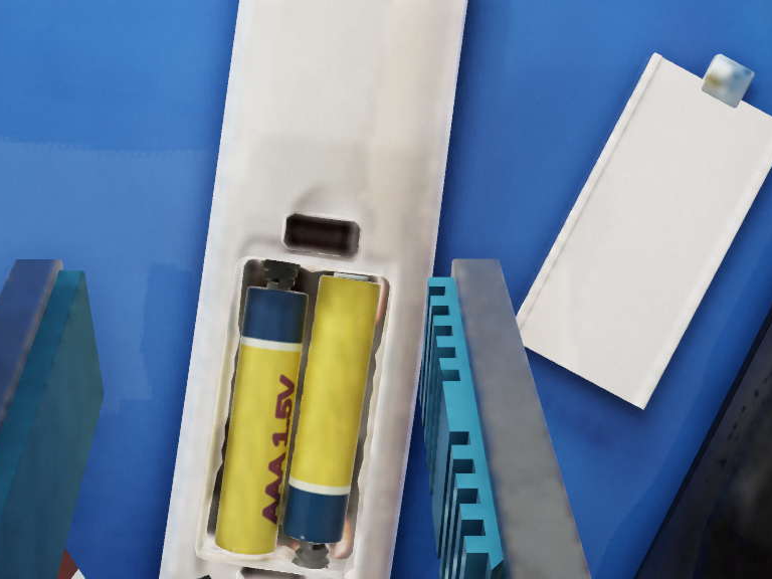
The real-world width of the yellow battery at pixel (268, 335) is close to one centimetre.
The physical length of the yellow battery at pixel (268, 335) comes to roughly four centimetres.
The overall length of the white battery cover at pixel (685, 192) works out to six centimetres.
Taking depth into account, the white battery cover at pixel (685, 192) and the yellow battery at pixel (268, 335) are eight centimetres apart.
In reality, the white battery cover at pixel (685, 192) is three centimetres wide.
